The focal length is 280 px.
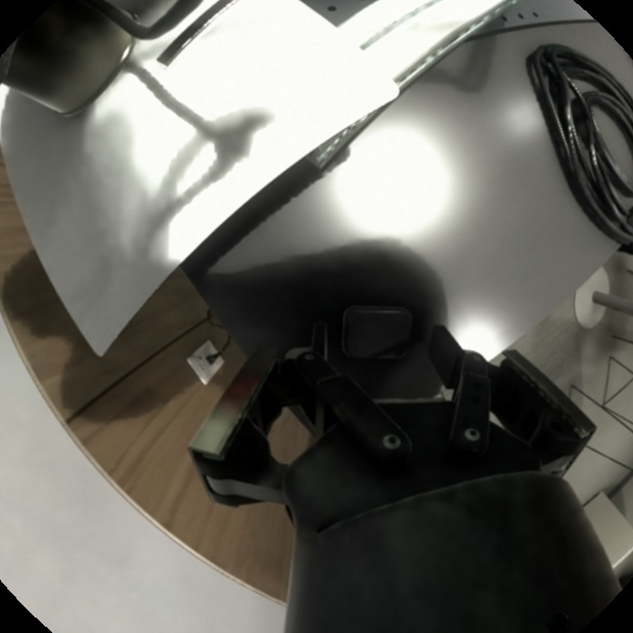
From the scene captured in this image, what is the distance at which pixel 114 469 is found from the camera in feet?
1.040

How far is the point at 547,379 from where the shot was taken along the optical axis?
0.090m

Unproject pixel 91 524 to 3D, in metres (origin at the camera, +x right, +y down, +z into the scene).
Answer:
(-0.308, 0.285, 0.221)

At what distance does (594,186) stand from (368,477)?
0.840 ft

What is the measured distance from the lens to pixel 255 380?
98 millimetres

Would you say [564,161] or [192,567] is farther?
[192,567]

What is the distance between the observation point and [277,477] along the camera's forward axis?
73mm

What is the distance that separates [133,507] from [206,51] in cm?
52.8

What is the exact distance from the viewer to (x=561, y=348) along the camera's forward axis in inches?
45.23

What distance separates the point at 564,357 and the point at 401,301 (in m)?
1.709

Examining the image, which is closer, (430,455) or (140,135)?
(430,455)

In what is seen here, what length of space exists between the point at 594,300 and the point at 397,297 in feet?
5.674

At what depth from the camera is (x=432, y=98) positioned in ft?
0.427

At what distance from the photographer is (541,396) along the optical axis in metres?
0.086

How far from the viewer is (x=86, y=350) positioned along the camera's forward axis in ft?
1.260

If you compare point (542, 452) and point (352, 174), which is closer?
point (542, 452)

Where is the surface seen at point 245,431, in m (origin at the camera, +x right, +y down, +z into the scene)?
(-0.022, 0.035, 0.079)

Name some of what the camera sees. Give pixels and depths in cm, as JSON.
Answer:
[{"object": "flat white board", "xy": [183, 96], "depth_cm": 8.6}, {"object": "black cable coil", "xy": [570, 138], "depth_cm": 11.3}, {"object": "small rounded block", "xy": [366, 330], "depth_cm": 16.6}]
